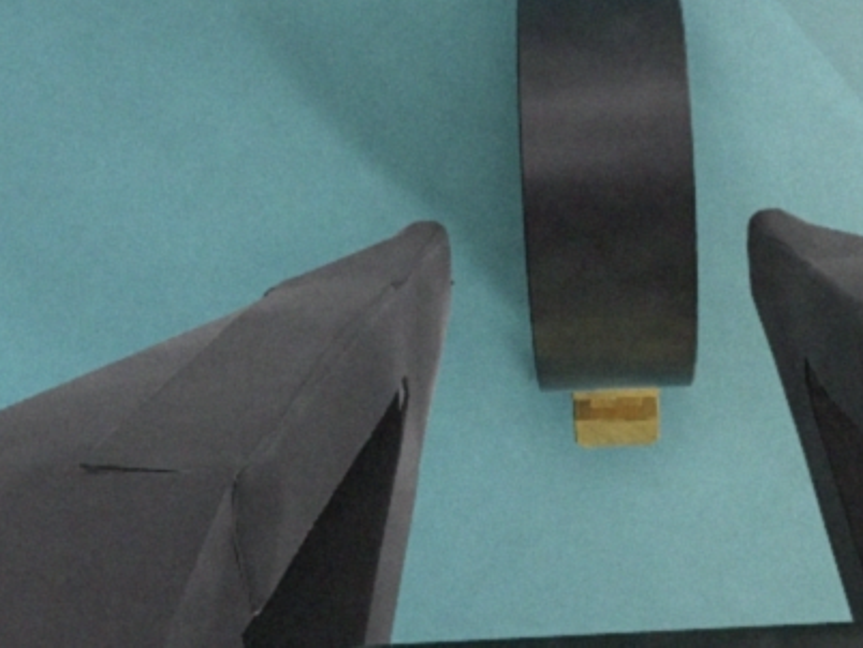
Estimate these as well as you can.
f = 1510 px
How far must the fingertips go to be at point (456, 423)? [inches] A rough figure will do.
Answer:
About 3 in straight-line.
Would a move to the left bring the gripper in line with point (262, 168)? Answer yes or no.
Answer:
yes
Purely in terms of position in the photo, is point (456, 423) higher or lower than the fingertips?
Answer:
In the photo, point (456, 423) appears lower than the fingertips.
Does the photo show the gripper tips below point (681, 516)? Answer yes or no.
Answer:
No.
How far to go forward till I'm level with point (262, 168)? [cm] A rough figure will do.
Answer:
4 cm along the approach axis.
